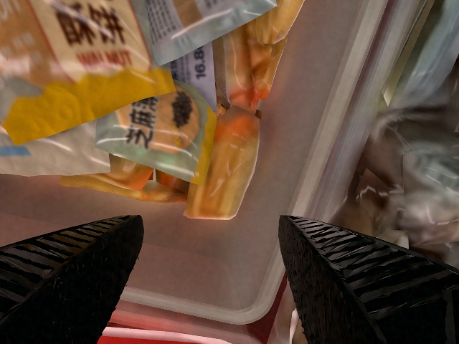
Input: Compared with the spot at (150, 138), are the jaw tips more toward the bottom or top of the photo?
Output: bottom
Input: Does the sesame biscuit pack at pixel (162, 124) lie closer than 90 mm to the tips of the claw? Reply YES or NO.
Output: NO
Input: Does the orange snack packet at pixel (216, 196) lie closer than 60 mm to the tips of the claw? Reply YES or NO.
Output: NO
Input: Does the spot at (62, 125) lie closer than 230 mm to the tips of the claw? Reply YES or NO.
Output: YES
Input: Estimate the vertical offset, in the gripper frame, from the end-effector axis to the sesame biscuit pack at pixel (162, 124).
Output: up: 21 mm
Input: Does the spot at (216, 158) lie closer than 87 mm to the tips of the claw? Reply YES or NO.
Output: NO
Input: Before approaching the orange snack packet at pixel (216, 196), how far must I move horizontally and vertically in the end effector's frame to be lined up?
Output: left: 4 mm, down: 41 mm
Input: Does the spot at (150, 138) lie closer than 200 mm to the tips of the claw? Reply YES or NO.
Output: YES
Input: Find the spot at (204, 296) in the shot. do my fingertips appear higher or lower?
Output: higher
